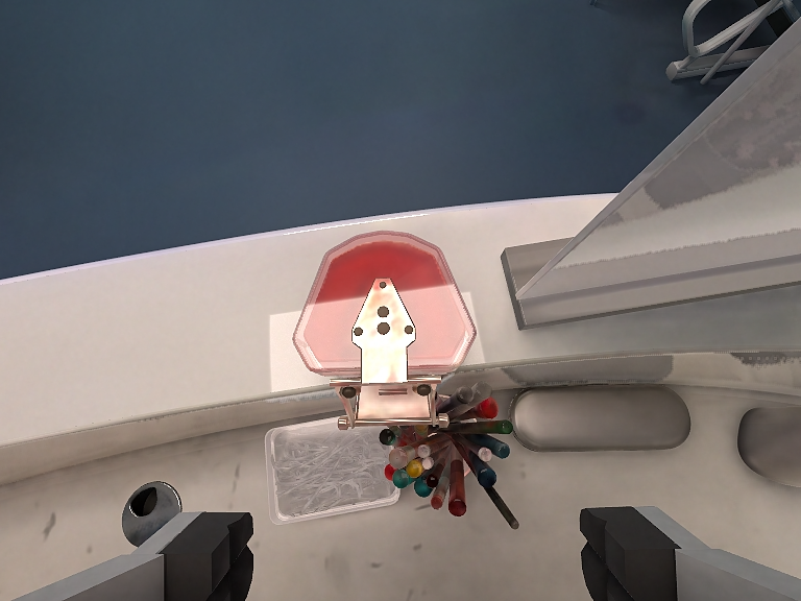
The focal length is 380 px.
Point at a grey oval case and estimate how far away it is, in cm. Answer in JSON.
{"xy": [615, 419], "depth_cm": 37.0}
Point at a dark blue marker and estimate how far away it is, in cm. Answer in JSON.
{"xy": [483, 475], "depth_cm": 25.2}
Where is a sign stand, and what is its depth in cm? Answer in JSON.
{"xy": [652, 248], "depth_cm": 15.7}
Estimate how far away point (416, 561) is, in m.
0.359
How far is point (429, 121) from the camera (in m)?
1.441
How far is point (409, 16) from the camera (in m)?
1.607
